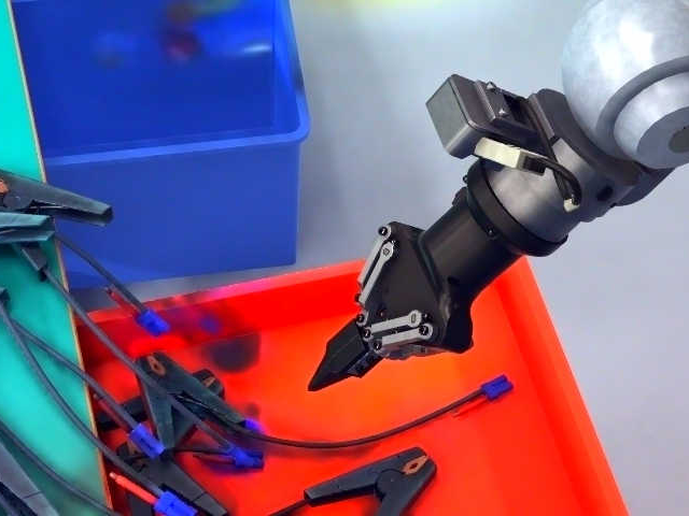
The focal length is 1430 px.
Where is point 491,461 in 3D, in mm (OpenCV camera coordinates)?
(139, 193, 1361)

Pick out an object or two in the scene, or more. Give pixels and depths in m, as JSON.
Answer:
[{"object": "black clamp", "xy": [387, 479], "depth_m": 1.326}]

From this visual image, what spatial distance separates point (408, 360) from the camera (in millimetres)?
1430

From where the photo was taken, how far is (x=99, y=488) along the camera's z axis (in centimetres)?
108.6

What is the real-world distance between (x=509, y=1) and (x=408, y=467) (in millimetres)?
1354

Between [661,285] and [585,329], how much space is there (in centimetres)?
14.6

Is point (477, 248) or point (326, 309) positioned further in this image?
point (326, 309)

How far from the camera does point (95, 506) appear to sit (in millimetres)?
1066

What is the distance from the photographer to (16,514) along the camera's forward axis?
105.2cm

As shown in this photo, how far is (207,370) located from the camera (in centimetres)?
139.8

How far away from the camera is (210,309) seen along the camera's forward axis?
1406mm

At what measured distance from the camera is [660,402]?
201.4cm

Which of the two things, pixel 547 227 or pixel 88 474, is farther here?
pixel 88 474

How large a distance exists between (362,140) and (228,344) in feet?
3.020

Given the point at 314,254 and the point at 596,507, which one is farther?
the point at 314,254

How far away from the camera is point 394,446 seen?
137.1 centimetres

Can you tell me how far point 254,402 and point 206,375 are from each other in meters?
0.054

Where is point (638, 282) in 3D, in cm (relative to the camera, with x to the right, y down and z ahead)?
(43.9, 3.6, 214.0)
